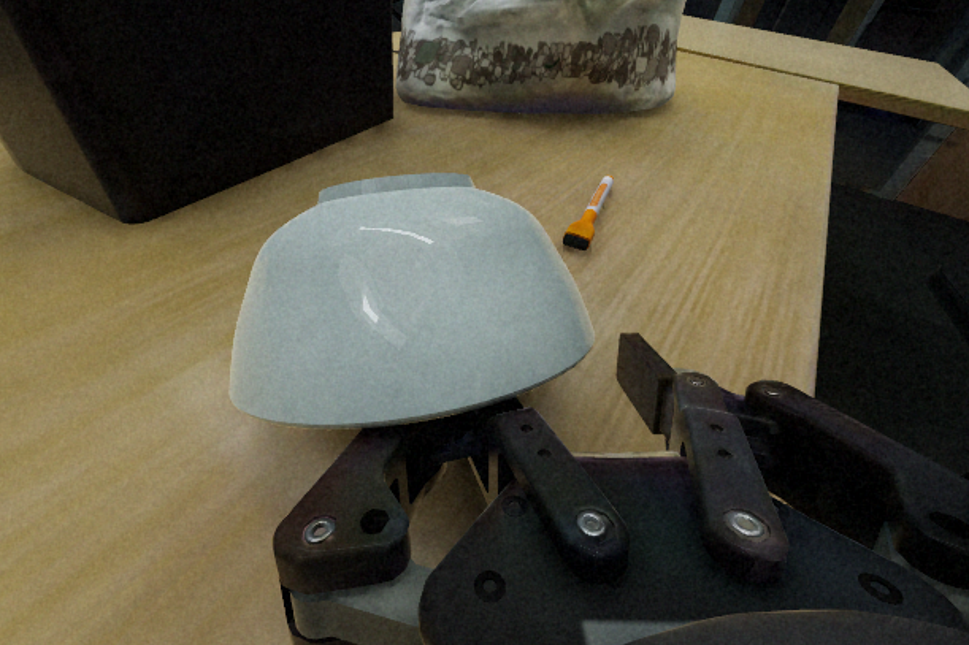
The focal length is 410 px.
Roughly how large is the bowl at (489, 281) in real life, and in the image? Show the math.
True size ~ 9.9 cm
Edge pixels: (237, 320), (572, 278)
Size in the image = sqrt((572 - 237)**2 + (320 - 278)**2) = 338 px
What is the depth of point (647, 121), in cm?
53.1
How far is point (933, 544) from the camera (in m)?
0.070
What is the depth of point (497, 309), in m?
0.106
